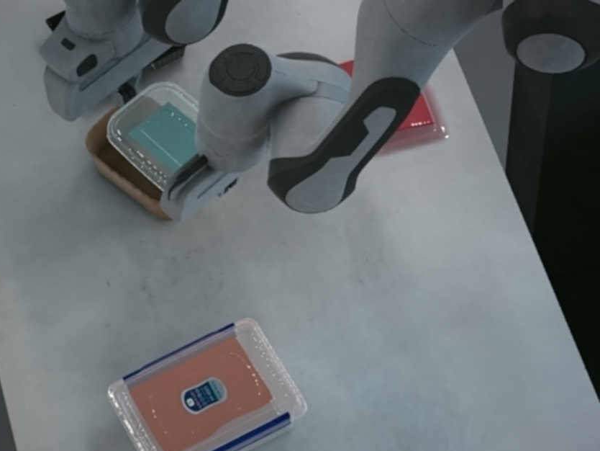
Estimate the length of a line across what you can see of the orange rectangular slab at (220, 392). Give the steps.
True span ≈ 20.3 cm
Endpoints: (131, 438), (281, 362)
Span in pixels = √((281 − 131)² + (438 − 362)²) = 168 px
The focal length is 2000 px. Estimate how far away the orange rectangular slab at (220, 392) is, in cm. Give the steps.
Depth = focal length × true span ÷ span in pixels = 2000 × 20.3 ÷ 168 = 241.7 cm
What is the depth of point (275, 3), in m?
2.78
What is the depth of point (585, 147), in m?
2.91
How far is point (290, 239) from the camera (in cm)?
258.4
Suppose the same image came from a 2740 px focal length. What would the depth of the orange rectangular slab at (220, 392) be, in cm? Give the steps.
Depth = focal length × true span ÷ span in pixels = 2740 × 20.3 ÷ 168 = 331.1 cm
